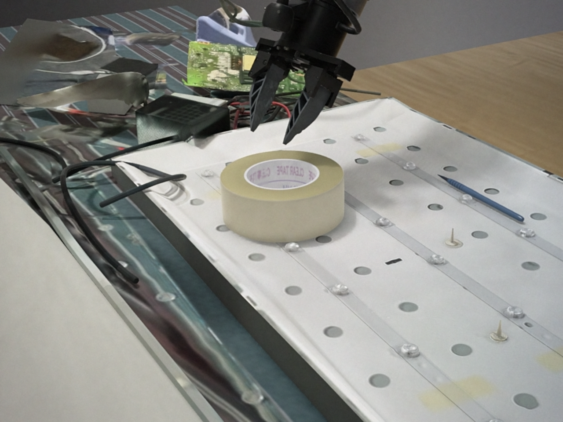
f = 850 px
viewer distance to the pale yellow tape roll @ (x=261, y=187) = 883 mm
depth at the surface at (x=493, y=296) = 771 mm
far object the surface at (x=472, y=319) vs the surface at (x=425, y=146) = the surface at (x=425, y=146)
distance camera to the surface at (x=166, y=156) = 1068 mm
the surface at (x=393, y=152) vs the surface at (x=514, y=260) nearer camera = the surface at (x=514, y=260)
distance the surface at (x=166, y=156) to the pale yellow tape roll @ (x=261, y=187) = 227 mm
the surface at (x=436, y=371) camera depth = 675 mm
